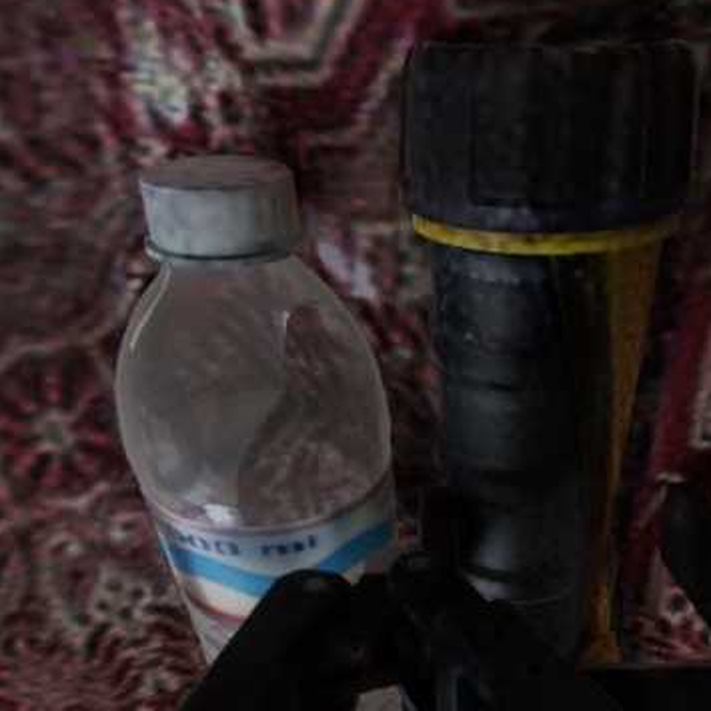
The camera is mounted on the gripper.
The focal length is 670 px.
> Of the surface at (x=3, y=343) and the surface at (x=605, y=423), which sits deeper in the scene?
the surface at (x=3, y=343)
> Of the surface at (x=371, y=89) and the surface at (x=81, y=515), which sits deeper in the scene?
the surface at (x=81, y=515)
> Of the surface at (x=521, y=43) and the surface at (x=43, y=335), which sits deeper in the scene?
the surface at (x=43, y=335)
> How far back from the lens is the surface at (x=115, y=305)?
182 mm
> I want to know how far the surface at (x=371, y=89) is from the surface at (x=605, y=423).
82 mm
